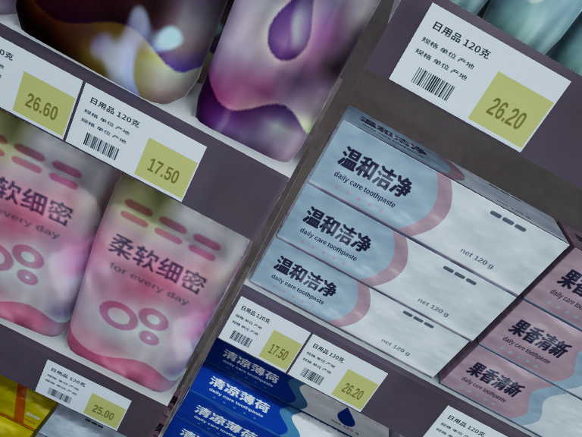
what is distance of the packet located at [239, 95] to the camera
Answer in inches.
11.8
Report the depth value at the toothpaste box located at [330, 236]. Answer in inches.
13.2
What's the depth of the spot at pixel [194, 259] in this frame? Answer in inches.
14.7
